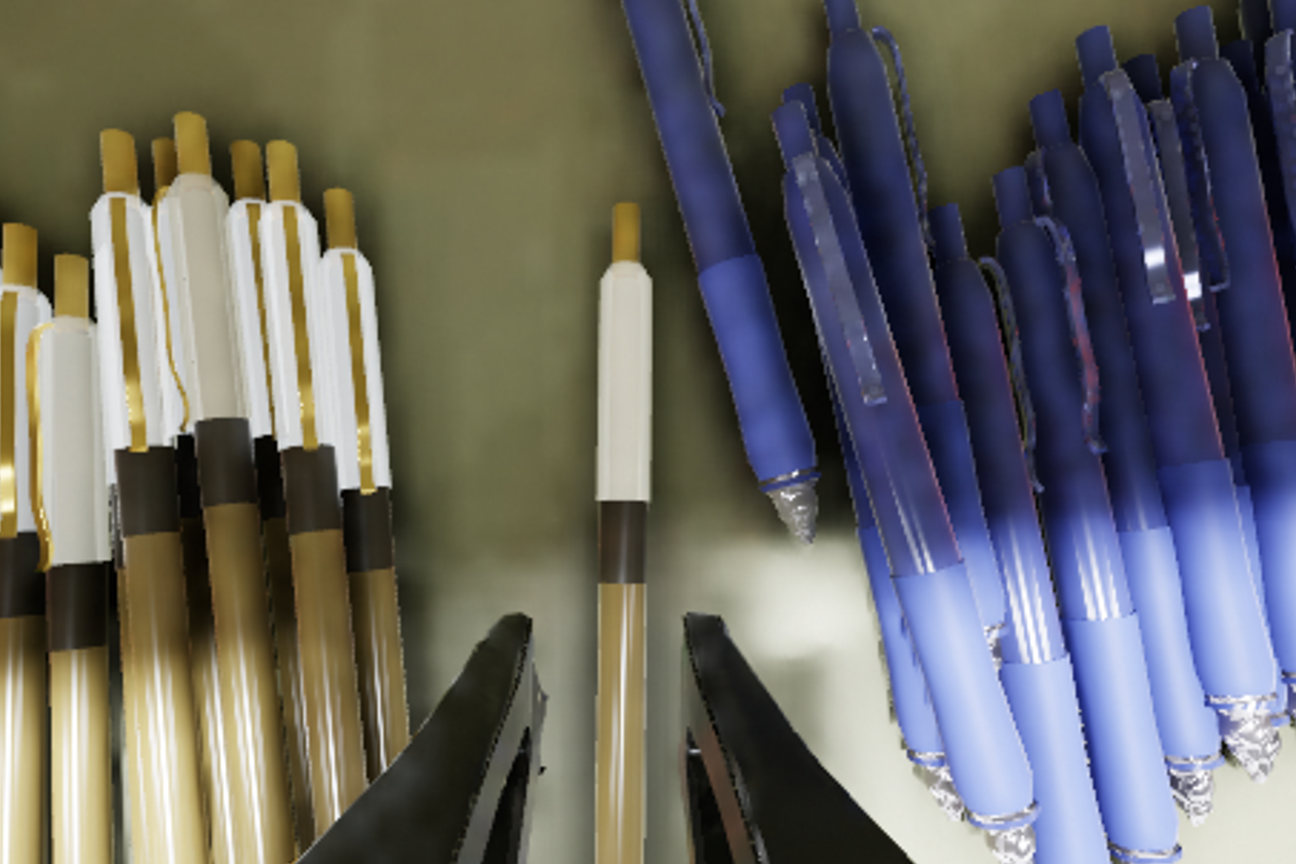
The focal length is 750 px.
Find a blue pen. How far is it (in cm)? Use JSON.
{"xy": [665, 15], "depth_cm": 14.4}
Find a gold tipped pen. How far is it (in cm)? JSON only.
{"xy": [622, 281], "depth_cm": 13.9}
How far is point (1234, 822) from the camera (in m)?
0.143
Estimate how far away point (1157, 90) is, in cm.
14.9
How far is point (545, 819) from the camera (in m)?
0.139
